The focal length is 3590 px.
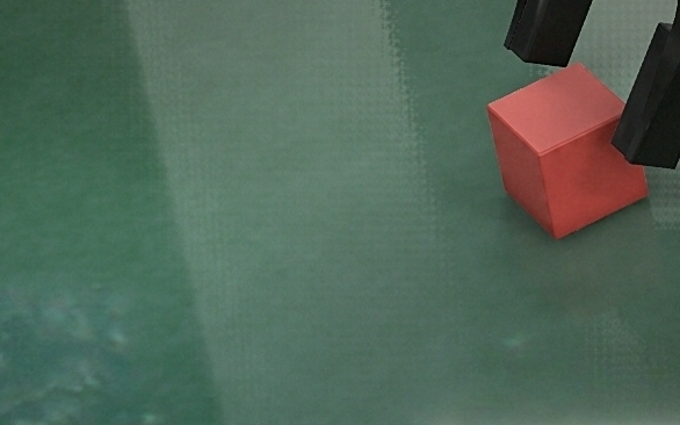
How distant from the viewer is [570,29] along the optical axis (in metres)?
1.170

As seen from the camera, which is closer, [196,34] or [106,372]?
[106,372]

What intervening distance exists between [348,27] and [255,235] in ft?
0.380

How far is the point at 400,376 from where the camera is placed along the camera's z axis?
1.114m

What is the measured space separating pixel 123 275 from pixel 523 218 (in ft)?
0.439

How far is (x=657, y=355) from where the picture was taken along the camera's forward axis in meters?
1.097

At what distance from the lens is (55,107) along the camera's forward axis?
1.268 metres

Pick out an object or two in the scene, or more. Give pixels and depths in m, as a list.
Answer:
- red block (550,185): 1.137 m

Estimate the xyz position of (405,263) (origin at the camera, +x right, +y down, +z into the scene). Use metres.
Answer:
(0.021, 0.016, 1.158)

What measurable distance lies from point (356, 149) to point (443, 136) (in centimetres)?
3.0

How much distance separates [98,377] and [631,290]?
17.2 cm

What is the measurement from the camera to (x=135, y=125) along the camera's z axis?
1249mm

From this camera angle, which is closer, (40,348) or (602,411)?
(602,411)

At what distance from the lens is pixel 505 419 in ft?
3.569

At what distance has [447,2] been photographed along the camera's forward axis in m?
1.270

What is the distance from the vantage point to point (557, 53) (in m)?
1.172

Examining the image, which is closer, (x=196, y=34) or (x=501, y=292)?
(x=501, y=292)

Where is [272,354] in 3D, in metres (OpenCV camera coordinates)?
(-0.021, 0.045, 1.135)
